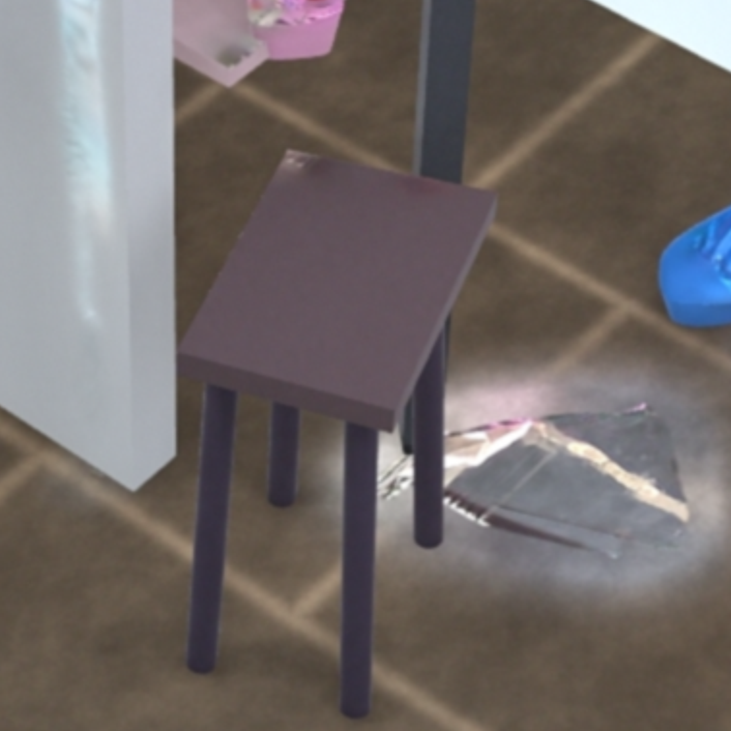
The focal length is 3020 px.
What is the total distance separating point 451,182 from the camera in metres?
2.986

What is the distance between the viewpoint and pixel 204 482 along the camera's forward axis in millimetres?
2863

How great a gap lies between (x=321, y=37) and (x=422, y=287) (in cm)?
27.1

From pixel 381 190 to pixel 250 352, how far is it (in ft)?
0.824

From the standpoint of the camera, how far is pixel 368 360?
2.703 m

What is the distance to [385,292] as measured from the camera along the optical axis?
276.5 centimetres

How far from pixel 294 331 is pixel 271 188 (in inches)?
7.71

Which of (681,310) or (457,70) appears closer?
(457,70)

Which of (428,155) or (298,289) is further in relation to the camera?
(428,155)

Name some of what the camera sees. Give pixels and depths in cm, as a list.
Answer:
- pink basket [294, 14]: 284.5 cm
- stool [304, 323]: 273.4 cm

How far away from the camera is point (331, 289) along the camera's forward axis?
276.7cm

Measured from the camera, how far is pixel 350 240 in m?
2.813

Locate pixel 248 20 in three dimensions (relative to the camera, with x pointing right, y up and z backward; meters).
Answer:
(-0.110, 0.325, -2.841)

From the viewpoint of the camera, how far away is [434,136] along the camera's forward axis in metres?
2.939

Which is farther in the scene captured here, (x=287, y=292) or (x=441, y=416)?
(x=441, y=416)

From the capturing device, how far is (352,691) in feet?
9.807

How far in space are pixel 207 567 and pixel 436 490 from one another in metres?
0.290

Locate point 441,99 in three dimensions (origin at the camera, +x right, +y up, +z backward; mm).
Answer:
(73, 256, -2906)
